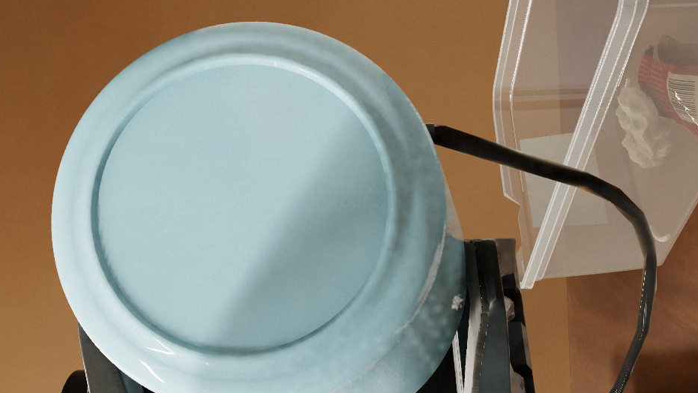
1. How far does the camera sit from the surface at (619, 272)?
731 mm
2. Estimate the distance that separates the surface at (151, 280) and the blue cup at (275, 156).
24 mm
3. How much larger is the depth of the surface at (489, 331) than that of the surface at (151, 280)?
57 mm
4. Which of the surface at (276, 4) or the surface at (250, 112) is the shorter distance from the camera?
the surface at (250, 112)
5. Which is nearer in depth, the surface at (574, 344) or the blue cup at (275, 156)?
the blue cup at (275, 156)
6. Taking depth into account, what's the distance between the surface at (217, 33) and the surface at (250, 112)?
14 mm
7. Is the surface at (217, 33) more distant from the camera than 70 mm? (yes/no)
yes
